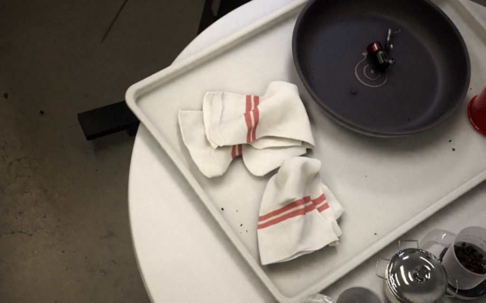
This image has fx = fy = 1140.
Operator: Estimate the real-world distance between the striped towel at pixel x=284, y=215 and the pot lid at pixel x=419, y=284.
(A) 0.74 metres (B) 0.34 metres (C) 0.23 metres (D) 0.50 metres
Robot: (C) 0.23 metres
Operator: Tell me the width of the striped towel at pixel x=284, y=215 in the real world.
(A) 0.13 metres (B) 0.27 metres
Robot: (A) 0.13 metres
Operator: What distance is the striped towel at pixel x=284, y=215 from the camera at?
(A) 15.54 metres (B) 3.64 metres (C) 7.52 metres (D) 1.76 metres
Robot: (D) 1.76 metres
Operator: i need the depth for the pot lid at pixel x=419, y=284
(A) 0.47 metres (B) 1.74 metres (C) 0.73 metres (D) 1.13 metres
Robot: (B) 1.74 metres
